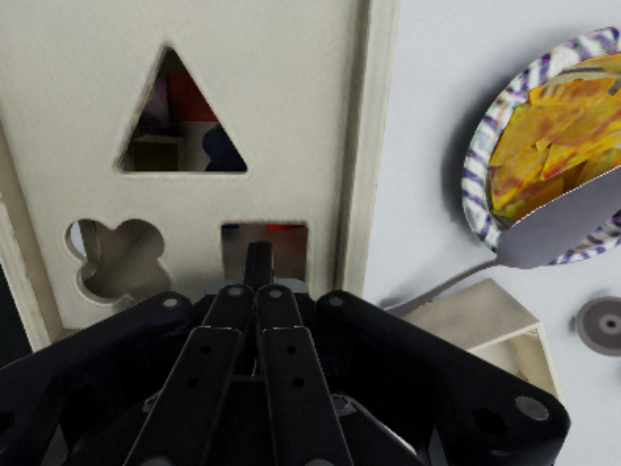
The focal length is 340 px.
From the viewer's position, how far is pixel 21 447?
5.6cm

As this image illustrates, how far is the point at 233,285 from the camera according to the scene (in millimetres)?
105

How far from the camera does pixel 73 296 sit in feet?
0.45

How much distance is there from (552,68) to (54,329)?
29.2cm

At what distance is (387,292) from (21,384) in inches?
10.90

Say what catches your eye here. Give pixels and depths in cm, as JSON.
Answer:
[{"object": "dark grey spatula", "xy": [518, 249], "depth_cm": 25.8}, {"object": "orange chip", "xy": [541, 123], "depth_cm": 22.7}]

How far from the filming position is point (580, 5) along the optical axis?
0.24 meters

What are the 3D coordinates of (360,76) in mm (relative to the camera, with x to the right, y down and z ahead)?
(14, -48, 108)

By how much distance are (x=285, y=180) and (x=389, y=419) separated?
0.08 m

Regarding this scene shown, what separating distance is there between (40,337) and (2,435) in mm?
96

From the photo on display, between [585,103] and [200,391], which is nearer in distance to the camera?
[200,391]

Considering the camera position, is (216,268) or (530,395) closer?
(530,395)

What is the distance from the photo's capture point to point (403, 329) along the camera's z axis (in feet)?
0.29

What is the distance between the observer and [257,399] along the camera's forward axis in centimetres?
7.1

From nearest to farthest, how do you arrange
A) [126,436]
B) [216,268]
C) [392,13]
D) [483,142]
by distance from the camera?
[126,436] → [392,13] → [216,268] → [483,142]

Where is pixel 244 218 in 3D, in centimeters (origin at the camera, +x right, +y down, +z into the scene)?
(-2.7, -0.6, 13.1)

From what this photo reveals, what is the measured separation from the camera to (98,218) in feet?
0.41

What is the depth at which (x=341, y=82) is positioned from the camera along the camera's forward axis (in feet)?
0.38
